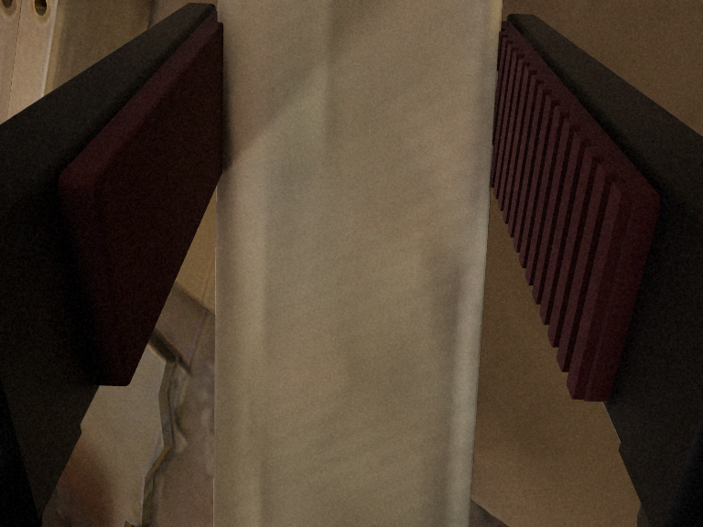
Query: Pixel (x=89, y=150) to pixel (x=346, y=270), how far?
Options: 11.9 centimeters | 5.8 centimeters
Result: 5.8 centimeters
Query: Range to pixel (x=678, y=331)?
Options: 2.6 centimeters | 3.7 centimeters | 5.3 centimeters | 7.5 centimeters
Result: 5.3 centimeters
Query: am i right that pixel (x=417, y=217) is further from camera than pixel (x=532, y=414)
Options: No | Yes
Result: No
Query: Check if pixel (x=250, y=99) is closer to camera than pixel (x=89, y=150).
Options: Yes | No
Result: No
